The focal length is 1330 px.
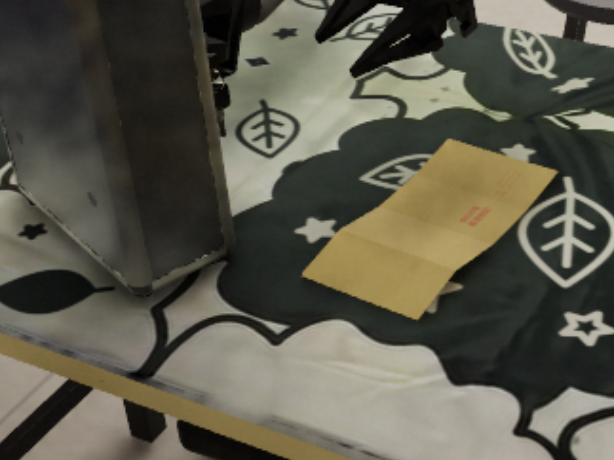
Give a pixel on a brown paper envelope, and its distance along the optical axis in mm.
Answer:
(470,215), 1081 mm

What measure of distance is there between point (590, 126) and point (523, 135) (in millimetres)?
61

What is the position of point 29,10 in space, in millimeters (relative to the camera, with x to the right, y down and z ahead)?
(-197, -156, 957)

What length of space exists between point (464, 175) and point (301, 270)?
0.178 metres

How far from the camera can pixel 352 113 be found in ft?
4.063

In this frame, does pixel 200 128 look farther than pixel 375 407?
Yes

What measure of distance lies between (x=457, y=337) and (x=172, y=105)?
10.44 inches

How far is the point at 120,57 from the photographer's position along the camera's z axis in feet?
3.016

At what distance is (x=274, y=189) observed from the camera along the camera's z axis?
114.5cm

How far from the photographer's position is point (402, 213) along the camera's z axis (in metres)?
1.091

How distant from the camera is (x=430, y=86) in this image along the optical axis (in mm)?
1267

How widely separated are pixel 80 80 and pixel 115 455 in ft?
3.685

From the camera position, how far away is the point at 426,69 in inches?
50.98

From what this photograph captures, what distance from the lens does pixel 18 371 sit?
2137 mm

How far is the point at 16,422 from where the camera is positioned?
2038 mm

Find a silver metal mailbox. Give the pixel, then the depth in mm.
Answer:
(130, 162), 962 mm

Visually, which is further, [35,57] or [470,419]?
[35,57]

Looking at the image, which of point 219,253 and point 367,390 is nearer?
point 367,390

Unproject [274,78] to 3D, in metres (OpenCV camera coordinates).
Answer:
(-0.031, -0.148, 1.306)
